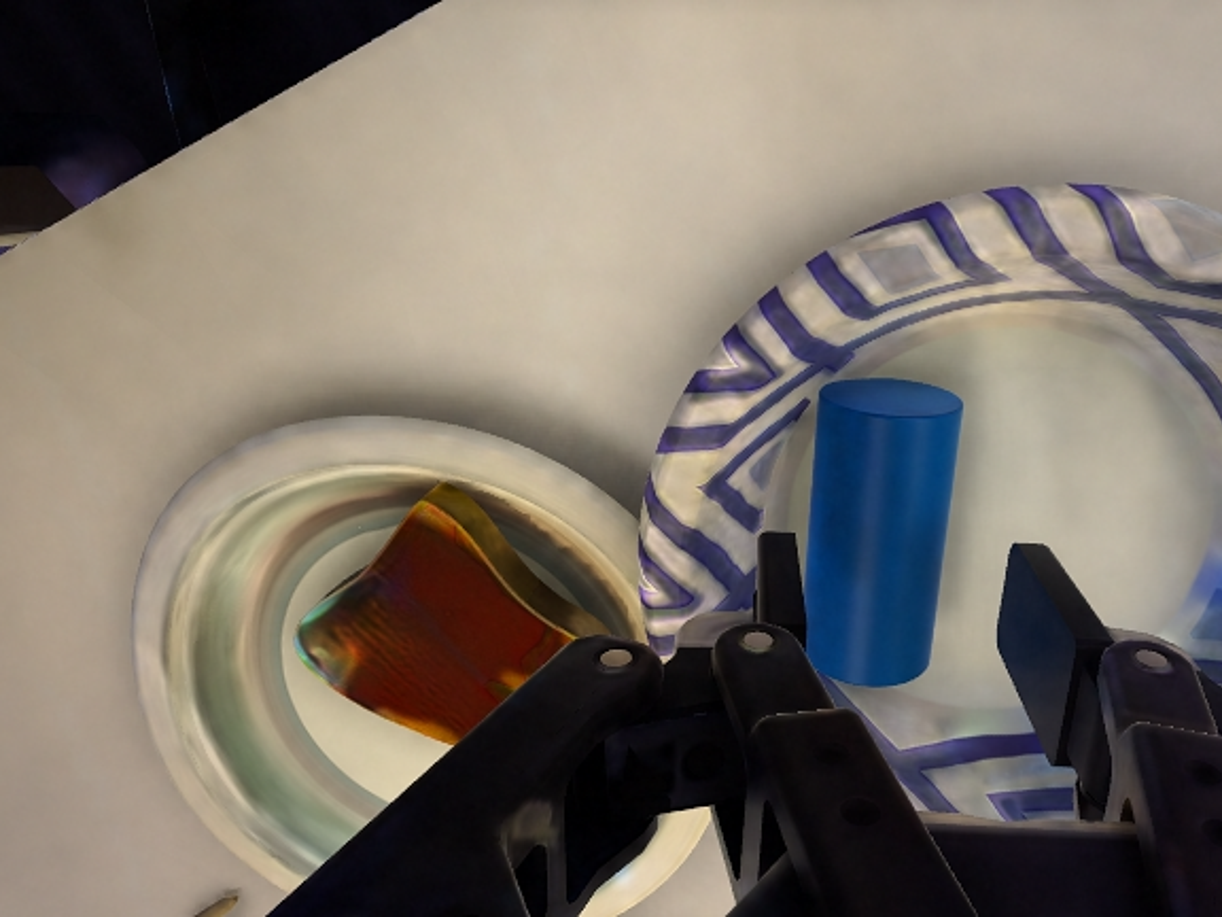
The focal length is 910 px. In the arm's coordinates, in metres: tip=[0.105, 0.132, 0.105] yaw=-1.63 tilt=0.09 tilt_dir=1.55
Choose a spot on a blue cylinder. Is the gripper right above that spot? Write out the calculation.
Blue cylinder: pixel (887, 480)
Going straight down, the gripper lands at: (892, 551)
Gap right in the image ~ -0.002 m
Gap up in the image ~ 0.015 m
Image right, in the arm's axes = (cos(yaw), sin(yaw)) = (cos(-1.63), sin(-1.63)) = (-0.059, -0.998)
Image up, in the arm's axes = (-sin(yaw), cos(yaw)) = (0.998, -0.059)
Move = gap right * image right + gap up * image up = -0.002 * (-0.059, -0.998) + 0.015 * (0.998, -0.059) = (0.015, 0.001) m
New position = tip + move = (0.105, 0.132) + (0.015, 0.001) = (0.120, 0.133) m
Length of the move = sqrt(0.015**2 + 0.001**2) = 0.015 m
Lined up (within 0.02 m)? 0.015 < 0.02, so yes
